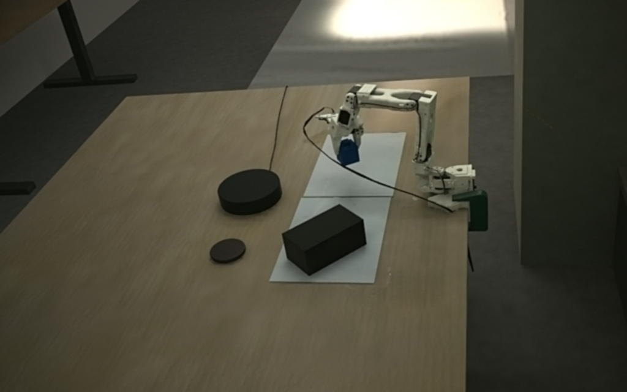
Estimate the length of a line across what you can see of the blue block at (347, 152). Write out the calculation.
True size ≈ 5.8 cm
Edge pixels: (345, 139), (349, 164)
Size in pixels = √((349 - 345)² + (164 - 139)²) = 25 px
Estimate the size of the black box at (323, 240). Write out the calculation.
True size ≈ 17.5 cm
Edge pixels: (287, 259), (363, 219)
Size in pixels = √((363 - 287)² + (259 - 219)²) = 86 px
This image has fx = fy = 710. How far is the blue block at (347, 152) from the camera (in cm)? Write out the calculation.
Distance = focal length × true size / size in pixels = 710 × 5.8 / 25 = 164.7 cm
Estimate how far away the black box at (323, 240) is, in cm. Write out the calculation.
Distance = focal length × true size / size in pixels = 710 × 17.5 / 86 = 144.5 cm
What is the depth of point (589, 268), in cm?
241.3
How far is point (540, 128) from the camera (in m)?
2.181
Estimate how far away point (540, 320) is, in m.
2.244
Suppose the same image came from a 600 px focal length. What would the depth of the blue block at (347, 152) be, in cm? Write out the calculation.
Distance = focal length × true size / size in pixels = 600 × 5.8 / 25 = 139.2 cm
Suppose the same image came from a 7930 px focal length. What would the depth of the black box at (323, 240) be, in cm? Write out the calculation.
Distance = focal length × true size / size in pixels = 7930 × 17.5 / 86 = 1613.7 cm
